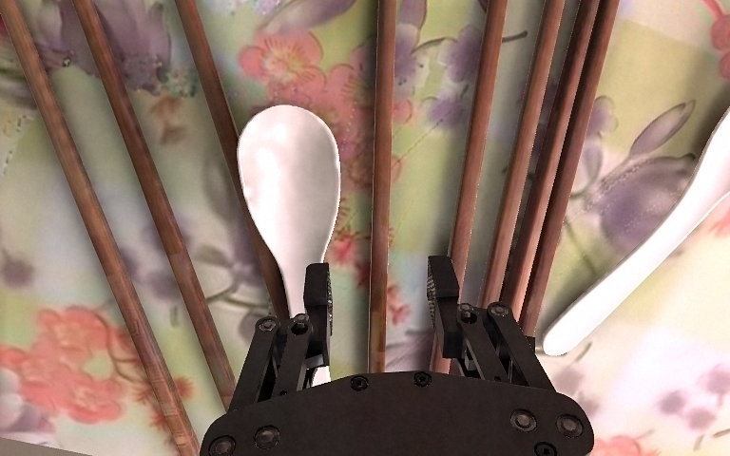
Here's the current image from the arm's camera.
**Question:** How much distance separates the camera from the white spoon @ (298, 173)? (in cm) No need to be exact.
**Answer:** 20 centimetres

**Question:** How far is the point at (181, 181) from where the picture was taken? (in cm) No need to be exact.
**Answer:** 20 centimetres

**Question:** Give the depth of the brown chopstick @ (547, 19) relative to the camera. (in cm) No need to be exact.
**Answer:** 18 centimetres

**Question:** For this image, determine the depth of the point at (330, 33). (in cm) No need to be exact.
**Answer:** 19 centimetres

**Question:** From where this photo was taken, how far away is the point at (682, 111)? (in cm) No need to be exact.
**Answer:** 20 centimetres

